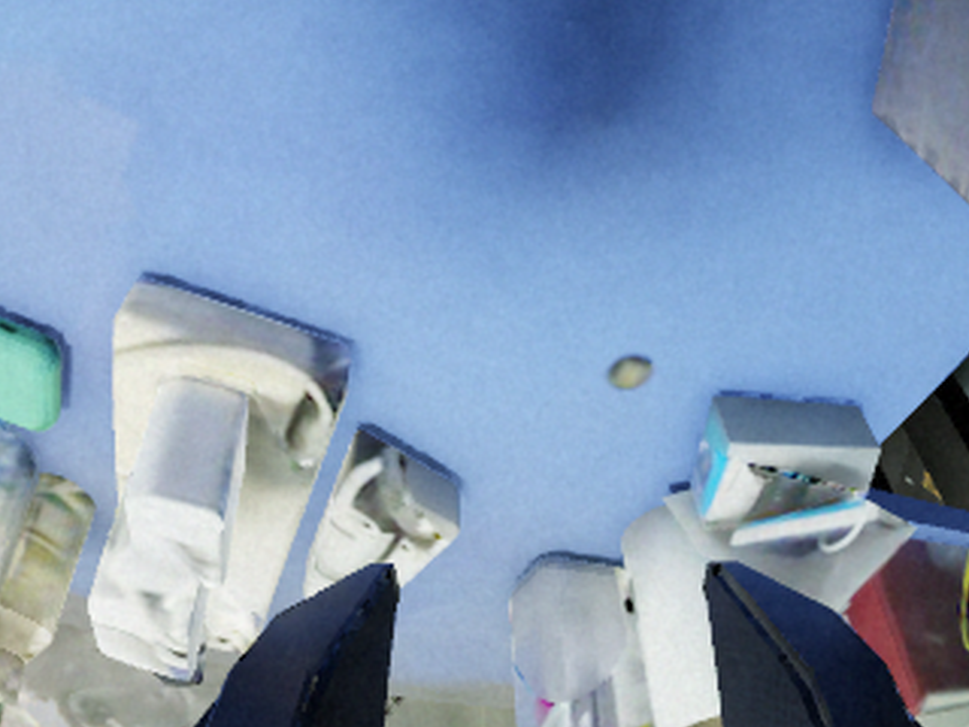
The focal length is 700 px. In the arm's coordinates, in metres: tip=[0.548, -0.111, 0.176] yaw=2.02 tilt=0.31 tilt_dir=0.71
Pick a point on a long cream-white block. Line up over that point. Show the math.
Long cream-white block: at (180, 580)
Spot straight below the gripper: (501, 120)
Gap right in the picture ≈ -0.097 m
Gap up in the picture ≈ -0.089 m
Picture right, in the arm's axes = (cos(yaw), sin(yaw)) = (cos(2.02), sin(2.02)) = (-0.434, 0.901)
Picture up, in the arm's axes = (-sin(yaw), cos(yaw)) = (-0.901, -0.434)
Move = gap right · picture right + gap up · picture up = -0.097 · (-0.434, 0.901) + (-0.089) · (-0.901, -0.434) = (0.122, -0.049) m
New position = tip + move = (0.548, -0.111) + (0.122, -0.049) = (0.670, -0.160) m
Distance to move = √(0.122² + (-0.049)²) = 0.131 m
Lined up to begin with (within 0.02 m)? 0.131 ≥ 0.02, so no
